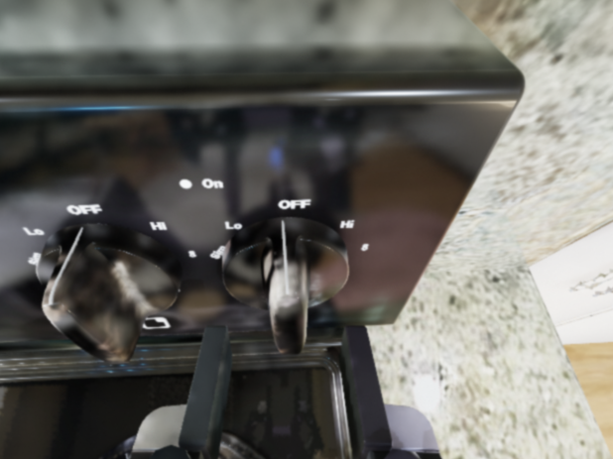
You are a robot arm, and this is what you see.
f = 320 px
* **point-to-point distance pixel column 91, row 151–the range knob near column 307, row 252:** 76 millimetres
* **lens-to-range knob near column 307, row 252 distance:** 117 millimetres
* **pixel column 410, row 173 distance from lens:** 111 millimetres
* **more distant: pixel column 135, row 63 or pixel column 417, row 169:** Pixel column 417, row 169
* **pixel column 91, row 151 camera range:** 92 millimetres
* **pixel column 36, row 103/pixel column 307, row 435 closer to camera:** Pixel column 36, row 103
